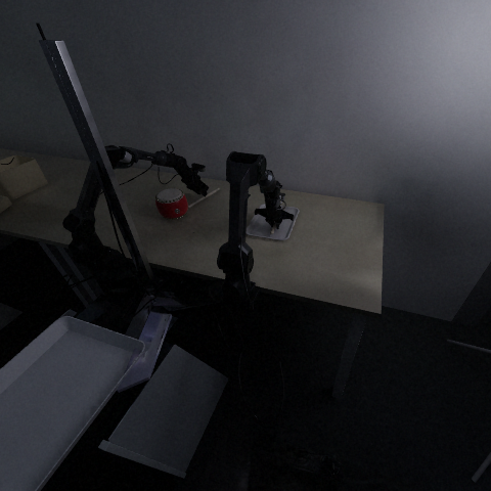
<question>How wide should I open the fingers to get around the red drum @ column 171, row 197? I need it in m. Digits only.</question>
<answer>0.13</answer>
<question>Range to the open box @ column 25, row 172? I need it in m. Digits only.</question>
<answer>1.45</answer>
